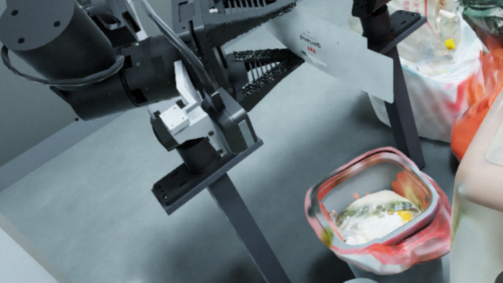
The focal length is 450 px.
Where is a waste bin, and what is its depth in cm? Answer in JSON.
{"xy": [331, 195], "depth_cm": 90.2}
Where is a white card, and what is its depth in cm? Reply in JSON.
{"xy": [293, 34], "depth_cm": 39.9}
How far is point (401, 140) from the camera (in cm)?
111.5
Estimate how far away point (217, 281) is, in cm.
111.3
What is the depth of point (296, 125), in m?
1.518
